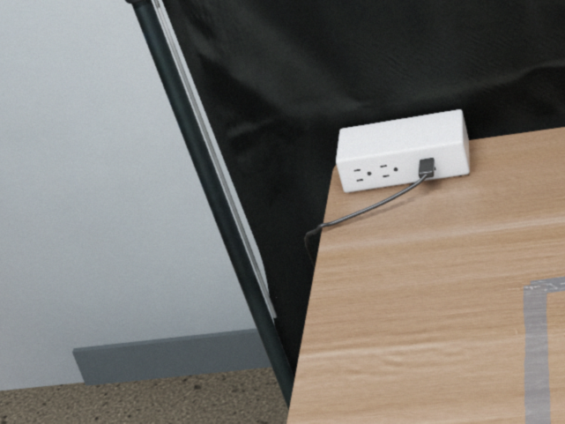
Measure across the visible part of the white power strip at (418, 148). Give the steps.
True size ≈ 14.4 cm
Edges: (336, 162), (468, 141)
Size in the image = √((468 - 336)² + (162 - 141)²) = 134 px
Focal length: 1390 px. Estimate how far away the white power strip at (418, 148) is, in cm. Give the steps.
Depth = focal length × true size / size in the image = 1390 × 14.4 / 134 = 149.4 cm
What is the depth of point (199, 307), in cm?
272.4
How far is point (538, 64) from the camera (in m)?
1.48
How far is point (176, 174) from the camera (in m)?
2.57
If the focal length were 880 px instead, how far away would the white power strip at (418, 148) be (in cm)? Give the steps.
Depth = focal length × true size / size in the image = 880 × 14.4 / 134 = 94.6 cm
